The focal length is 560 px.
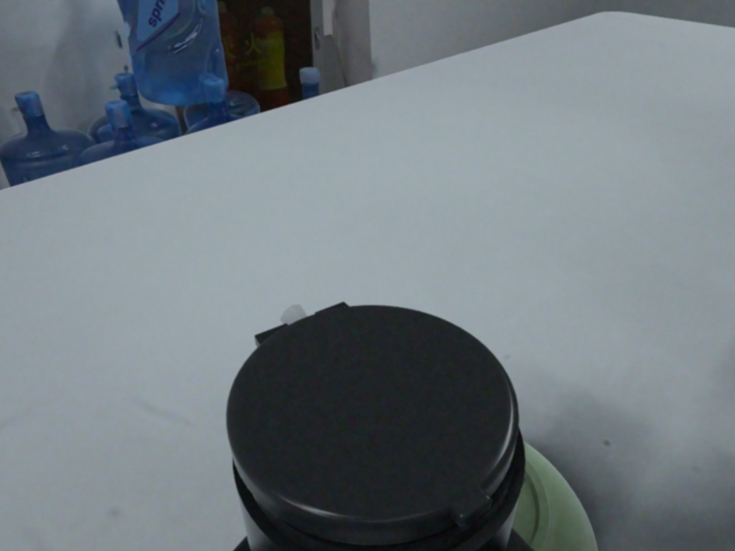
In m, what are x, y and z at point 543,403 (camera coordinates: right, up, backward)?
(0.079, -0.057, -0.247)

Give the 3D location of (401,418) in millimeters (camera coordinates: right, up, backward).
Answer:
(4, -17, -66)

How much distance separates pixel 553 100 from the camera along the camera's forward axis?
1.924ft

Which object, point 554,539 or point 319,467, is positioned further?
point 554,539

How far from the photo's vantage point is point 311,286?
32.0 centimetres

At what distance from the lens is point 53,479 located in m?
0.218

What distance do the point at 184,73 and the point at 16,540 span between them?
1.607m

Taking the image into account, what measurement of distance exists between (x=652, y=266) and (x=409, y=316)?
30.2 centimetres

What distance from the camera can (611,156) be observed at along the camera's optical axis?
0.468 metres

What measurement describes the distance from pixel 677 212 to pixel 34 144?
1656mm

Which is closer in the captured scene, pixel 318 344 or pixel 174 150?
pixel 318 344

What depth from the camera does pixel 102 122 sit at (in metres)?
1.732

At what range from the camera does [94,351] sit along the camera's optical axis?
0.277 meters

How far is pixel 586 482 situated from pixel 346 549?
188mm

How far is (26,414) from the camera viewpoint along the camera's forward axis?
0.245 meters

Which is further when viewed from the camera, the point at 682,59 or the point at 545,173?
the point at 682,59

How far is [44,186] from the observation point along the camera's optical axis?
42.6 centimetres

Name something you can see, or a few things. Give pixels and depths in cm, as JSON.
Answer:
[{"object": "seasoning shaker bottle", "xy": [347, 399], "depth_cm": 6.8}]
